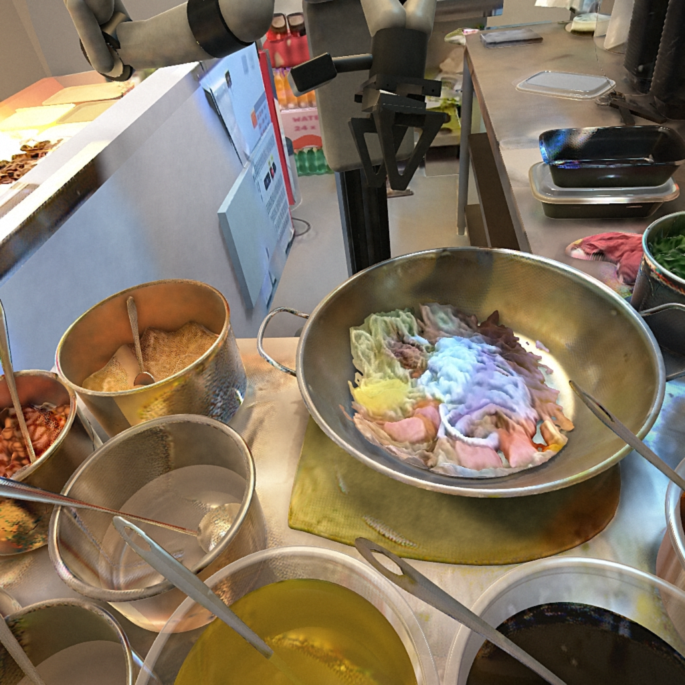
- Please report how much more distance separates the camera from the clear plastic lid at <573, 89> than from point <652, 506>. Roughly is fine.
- Behind point <652, 506>, at a greater camera distance, sits the clear plastic lid at <573, 89>, by 0.72 metres.
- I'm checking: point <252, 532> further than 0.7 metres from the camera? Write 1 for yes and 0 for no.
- 0
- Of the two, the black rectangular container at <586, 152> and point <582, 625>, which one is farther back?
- Checking the black rectangular container at <586, 152> against point <582, 625>, the farther from the camera turns out to be the black rectangular container at <586, 152>.
